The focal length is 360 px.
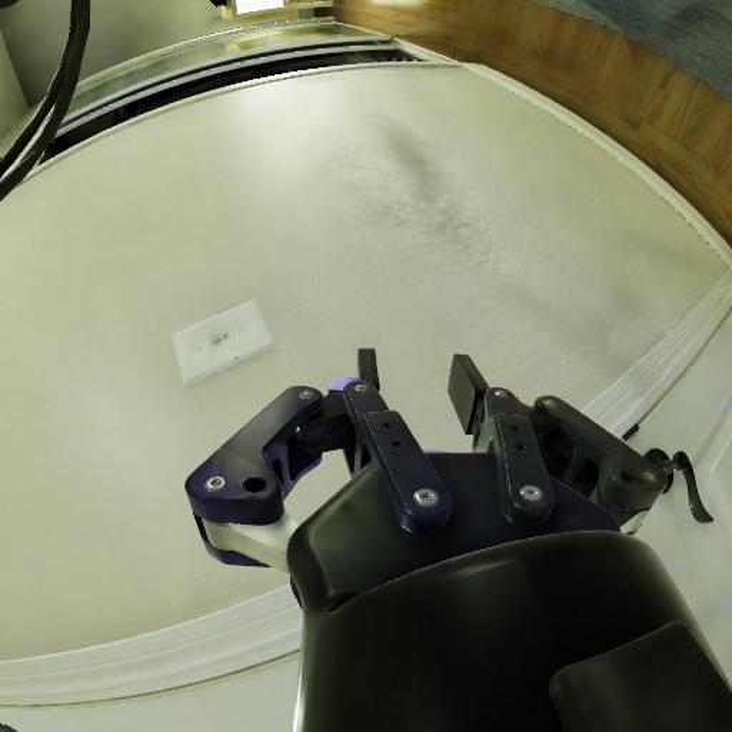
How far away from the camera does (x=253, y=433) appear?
0.316 ft

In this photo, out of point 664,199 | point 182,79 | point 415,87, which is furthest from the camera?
point 182,79

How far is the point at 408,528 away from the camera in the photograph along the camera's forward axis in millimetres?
71

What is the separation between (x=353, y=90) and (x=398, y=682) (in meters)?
1.23

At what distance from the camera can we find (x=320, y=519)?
0.07 meters

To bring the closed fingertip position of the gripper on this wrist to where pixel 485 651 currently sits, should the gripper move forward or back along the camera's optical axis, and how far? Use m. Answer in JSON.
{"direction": "back", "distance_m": 0.144}

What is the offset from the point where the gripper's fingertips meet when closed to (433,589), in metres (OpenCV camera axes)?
(-0.014, 0.025, -0.135)

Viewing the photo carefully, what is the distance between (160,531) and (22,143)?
0.38 m

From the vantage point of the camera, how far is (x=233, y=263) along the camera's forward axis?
504mm

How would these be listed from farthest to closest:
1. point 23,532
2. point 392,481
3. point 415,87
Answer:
point 415,87 → point 23,532 → point 392,481

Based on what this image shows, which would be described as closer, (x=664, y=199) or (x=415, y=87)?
(x=664, y=199)

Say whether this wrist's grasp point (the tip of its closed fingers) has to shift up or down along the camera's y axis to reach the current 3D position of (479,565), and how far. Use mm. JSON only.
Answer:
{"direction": "down", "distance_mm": 23}

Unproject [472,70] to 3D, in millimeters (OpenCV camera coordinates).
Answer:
(441, -1221, 1118)

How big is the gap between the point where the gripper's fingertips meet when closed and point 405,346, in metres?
0.27

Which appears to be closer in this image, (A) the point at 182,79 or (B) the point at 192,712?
(B) the point at 192,712

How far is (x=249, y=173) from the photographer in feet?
2.07

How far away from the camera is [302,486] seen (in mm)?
356

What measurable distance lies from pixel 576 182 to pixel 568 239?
0.27m

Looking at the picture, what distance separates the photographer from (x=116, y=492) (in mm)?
334

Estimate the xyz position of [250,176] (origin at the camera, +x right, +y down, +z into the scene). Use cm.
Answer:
(-22.5, -37.1, 62.5)

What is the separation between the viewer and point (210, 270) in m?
0.50

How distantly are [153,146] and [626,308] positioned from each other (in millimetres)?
1130

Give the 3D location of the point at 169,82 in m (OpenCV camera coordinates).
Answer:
(-0.955, -1.379, 1.210)

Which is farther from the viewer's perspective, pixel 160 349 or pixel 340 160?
pixel 340 160

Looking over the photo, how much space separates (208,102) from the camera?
0.87 meters

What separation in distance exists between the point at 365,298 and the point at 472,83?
3.841 ft

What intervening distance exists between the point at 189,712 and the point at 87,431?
355 mm
